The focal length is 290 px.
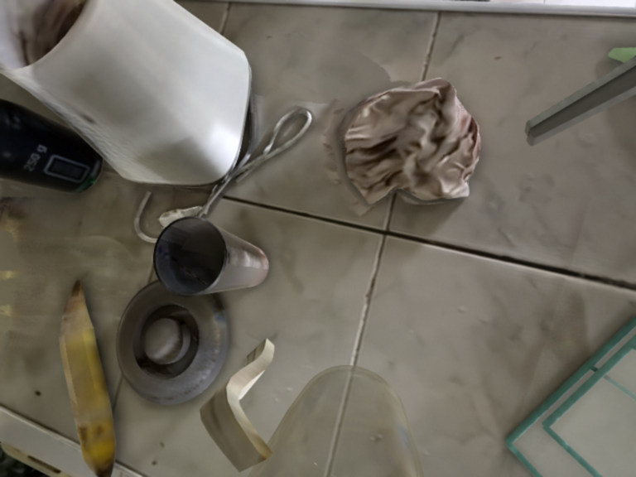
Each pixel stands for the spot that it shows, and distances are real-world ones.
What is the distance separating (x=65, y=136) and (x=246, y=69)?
0.739ft

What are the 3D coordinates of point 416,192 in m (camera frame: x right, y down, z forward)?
(0.100, -0.047, 0.295)

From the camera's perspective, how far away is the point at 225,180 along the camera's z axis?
331mm

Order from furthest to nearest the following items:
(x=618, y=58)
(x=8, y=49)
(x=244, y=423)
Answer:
(x=618, y=58), (x=8, y=49), (x=244, y=423)

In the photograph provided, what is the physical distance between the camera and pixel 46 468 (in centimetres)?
81.5

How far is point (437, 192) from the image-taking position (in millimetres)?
286

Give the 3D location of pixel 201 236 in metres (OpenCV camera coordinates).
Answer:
(-0.108, -0.002, 0.269)

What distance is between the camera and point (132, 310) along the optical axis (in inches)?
12.83

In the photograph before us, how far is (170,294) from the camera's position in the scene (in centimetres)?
32.1

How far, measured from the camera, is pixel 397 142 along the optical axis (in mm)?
290

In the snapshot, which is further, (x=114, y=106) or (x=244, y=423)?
(x=114, y=106)

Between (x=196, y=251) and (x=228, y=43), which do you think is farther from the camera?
(x=228, y=43)

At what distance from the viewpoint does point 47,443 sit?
81.5 cm

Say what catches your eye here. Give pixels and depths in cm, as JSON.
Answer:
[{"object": "metallic cup", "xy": [179, 266], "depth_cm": 25.5}, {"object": "dark lid", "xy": [180, 331], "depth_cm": 31.0}, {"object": "yellow banana", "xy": [79, 376], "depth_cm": 31.8}, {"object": "crumpled rag", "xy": [375, 137], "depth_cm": 29.2}, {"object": "clear blender jar", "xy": [352, 434], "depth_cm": 16.6}, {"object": "teal grid panel", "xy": [541, 464], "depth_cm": 24.0}]

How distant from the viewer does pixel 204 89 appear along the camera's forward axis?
272mm

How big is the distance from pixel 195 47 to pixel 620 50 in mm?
400

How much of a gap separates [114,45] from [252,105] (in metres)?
0.16

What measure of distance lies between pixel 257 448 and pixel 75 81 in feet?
0.86
